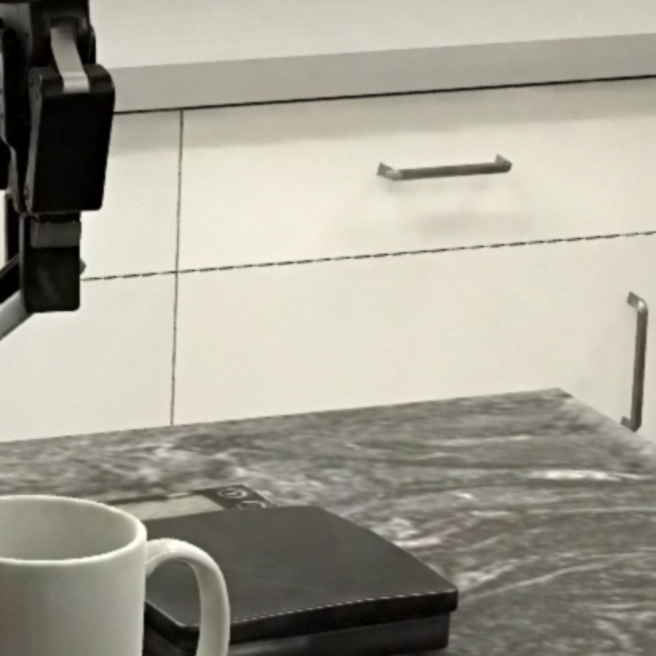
point (177, 492) → point (7, 304) length (feet) = 1.0
point (93, 67) z distance from camera (feet) = 5.7
point (7, 304) distance from lens (feet) = 5.9
measured depth of point (177, 492) (feet) = 6.8
